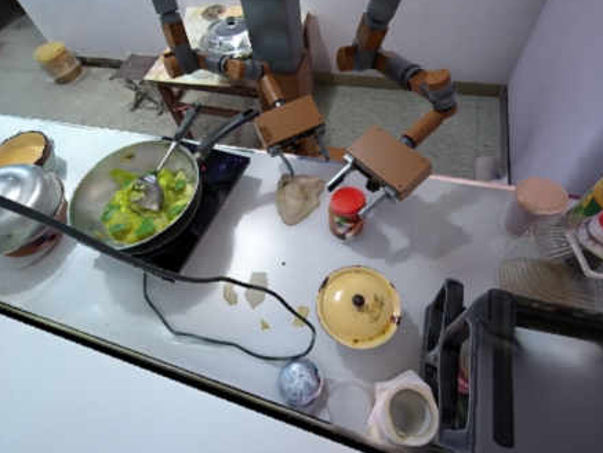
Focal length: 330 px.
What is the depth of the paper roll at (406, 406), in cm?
43.5
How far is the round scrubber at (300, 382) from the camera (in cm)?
60.1
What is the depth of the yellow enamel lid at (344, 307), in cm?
59.2
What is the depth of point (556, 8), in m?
1.437
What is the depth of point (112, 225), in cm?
77.9
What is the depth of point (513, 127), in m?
1.692
